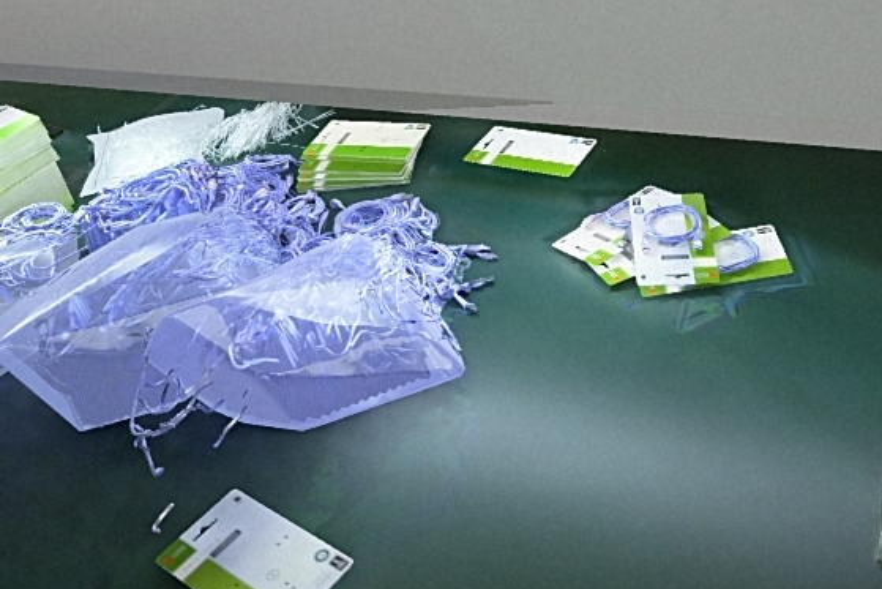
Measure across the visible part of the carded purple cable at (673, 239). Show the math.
Real span: about 10.0 cm
Edges: (633, 243), (711, 236)
Span in pixels = sqrt((711 - 633)^2 + (243 - 236)^2) = 78 px
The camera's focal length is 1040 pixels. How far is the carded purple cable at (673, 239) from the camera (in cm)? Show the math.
Depth = focal length * real span / span in pixels = 1040 * 10.0 / 78 = 133.3 cm
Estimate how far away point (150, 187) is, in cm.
144.6
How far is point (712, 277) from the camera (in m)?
1.25
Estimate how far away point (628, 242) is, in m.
1.33
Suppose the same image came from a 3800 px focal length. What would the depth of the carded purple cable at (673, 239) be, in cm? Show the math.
Depth = focal length * real span / span in pixels = 3800 * 10.0 / 78 = 487.2 cm
